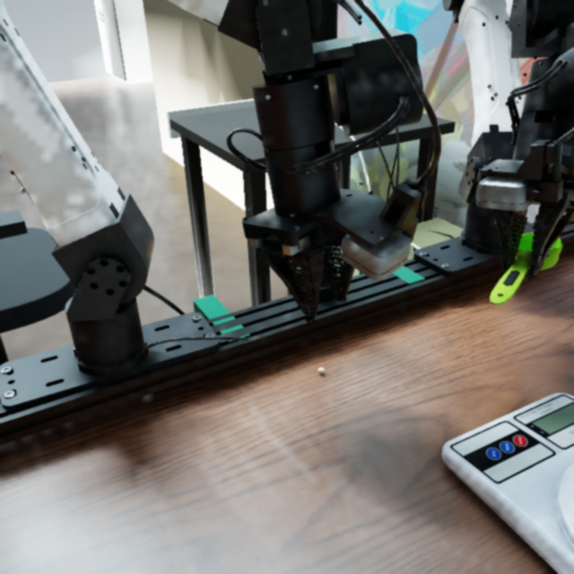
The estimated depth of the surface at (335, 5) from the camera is 52 centimeters.
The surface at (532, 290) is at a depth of 73 centimeters.
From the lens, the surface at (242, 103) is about 172 centimeters away.
